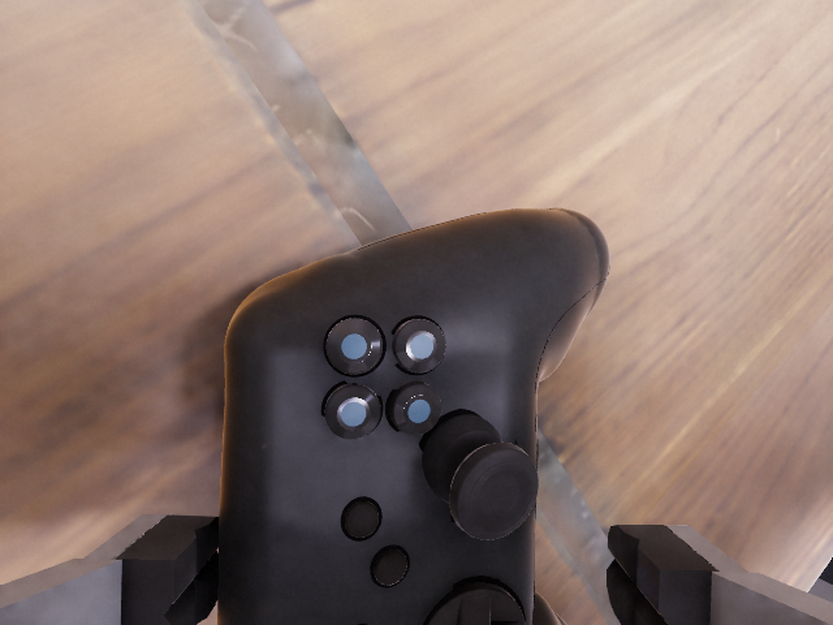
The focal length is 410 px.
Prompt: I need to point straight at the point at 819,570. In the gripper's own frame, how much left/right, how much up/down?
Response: right: 18.4 cm, down: 7.0 cm

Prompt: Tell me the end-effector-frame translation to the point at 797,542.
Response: right: 16.9 cm, down: 5.4 cm, forward: 9.6 cm

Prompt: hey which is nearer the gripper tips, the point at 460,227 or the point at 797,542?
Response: point at 460,227

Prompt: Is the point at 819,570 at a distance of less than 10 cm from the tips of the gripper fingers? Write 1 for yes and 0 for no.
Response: 0

